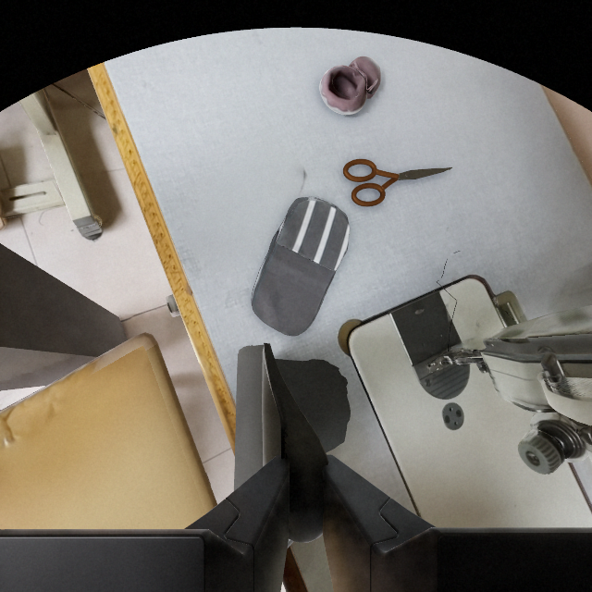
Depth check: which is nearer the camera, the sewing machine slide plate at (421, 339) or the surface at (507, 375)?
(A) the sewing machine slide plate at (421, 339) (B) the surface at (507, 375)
B
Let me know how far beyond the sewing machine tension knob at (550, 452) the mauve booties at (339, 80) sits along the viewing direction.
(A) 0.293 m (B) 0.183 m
B
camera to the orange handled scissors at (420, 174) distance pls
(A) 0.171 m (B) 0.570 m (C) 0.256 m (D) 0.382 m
D
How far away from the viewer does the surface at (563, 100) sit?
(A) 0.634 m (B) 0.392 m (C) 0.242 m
A
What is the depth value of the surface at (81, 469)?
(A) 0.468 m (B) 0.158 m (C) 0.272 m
A
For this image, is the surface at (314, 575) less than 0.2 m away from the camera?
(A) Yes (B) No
B
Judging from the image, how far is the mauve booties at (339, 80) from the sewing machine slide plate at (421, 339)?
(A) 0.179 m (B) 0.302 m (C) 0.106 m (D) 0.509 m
B
